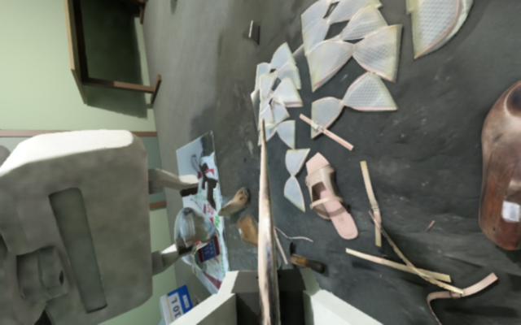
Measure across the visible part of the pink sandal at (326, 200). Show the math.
Physical size ≈ 23.7 cm
Edge pixels: (310, 159), (341, 236)
Size in the image = √((341 − 310)² + (236 − 159)²) = 83 px
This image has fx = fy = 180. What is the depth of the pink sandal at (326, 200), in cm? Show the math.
Depth = focal length × physical size ÷ size in the image = 180 × 23.7 ÷ 83 = 51.4 cm
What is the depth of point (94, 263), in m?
0.153
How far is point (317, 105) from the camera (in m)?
0.530
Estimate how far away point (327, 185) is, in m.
0.493
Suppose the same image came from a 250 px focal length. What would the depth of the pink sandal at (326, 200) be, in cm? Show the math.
Depth = focal length × physical size ÷ size in the image = 250 × 23.7 ÷ 83 = 71.4 cm
